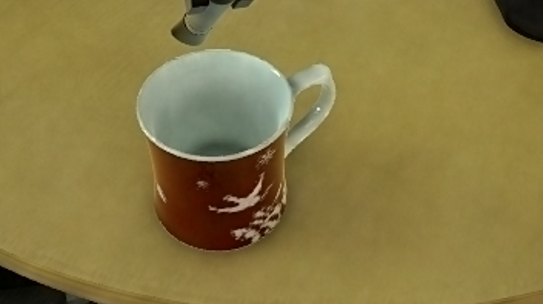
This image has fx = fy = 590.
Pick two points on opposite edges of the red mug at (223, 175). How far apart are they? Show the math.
True size ≈ 12.7 cm
Edges: (211, 251), (243, 52)
Size in the image = sqrt((243 - 211)^2 + (251 - 52)^2) = 202 px
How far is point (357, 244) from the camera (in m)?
0.38
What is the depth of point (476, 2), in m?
0.58
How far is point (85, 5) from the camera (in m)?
0.58
